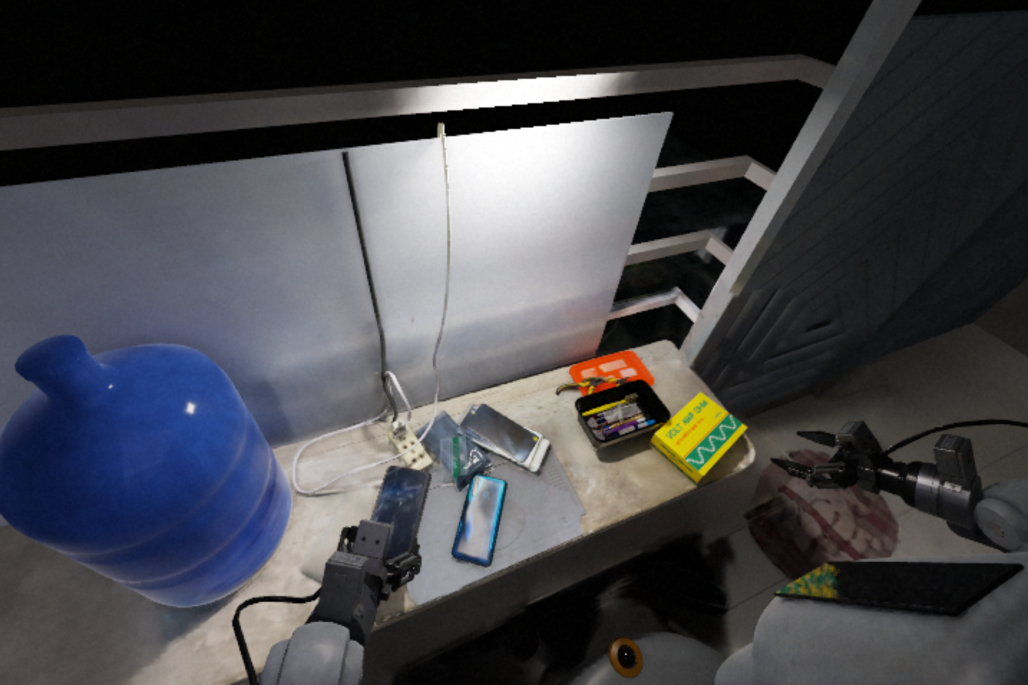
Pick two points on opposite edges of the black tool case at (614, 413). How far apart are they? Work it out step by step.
Real size ≈ 19.6 cm
Endpoints: (580, 425), (659, 399)
Apparent size = √((659 − 580)² + (425 − 399)²) = 83 px
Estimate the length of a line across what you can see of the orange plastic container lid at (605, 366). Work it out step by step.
Real size ≈ 19.7 cm
Endpoints: (572, 365), (647, 368)
Apparent size = √((647 − 572)² + (368 − 365)²) = 75 px
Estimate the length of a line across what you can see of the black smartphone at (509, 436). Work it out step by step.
Real size ≈ 14.9 cm
Endpoints: (474, 414), (531, 450)
Apparent size = √((531 − 474)² + (450 − 414)²) = 67 px
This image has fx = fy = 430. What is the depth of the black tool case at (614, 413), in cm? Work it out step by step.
Distance from the camera = focal length × real size / apparent size = 430 × 19.6 / 83 = 101.5 cm
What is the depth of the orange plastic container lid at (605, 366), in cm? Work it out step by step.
Distance from the camera = focal length × real size / apparent size = 430 × 19.7 / 75 = 112.9 cm
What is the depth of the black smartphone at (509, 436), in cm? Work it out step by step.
Distance from the camera = focal length × real size / apparent size = 430 × 14.9 / 67 = 95.6 cm
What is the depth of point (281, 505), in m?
0.76
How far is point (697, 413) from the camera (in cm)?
97.1
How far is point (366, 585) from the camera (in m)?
0.55
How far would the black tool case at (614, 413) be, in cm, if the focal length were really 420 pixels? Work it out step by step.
Distance from the camera = focal length × real size / apparent size = 420 × 19.6 / 83 = 99.2 cm
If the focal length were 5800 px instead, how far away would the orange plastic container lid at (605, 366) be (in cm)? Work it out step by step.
Distance from the camera = focal length × real size / apparent size = 5800 × 19.7 / 75 = 1523.5 cm
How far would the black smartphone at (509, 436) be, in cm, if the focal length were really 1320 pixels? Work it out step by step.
Distance from the camera = focal length × real size / apparent size = 1320 × 14.9 / 67 = 293.6 cm
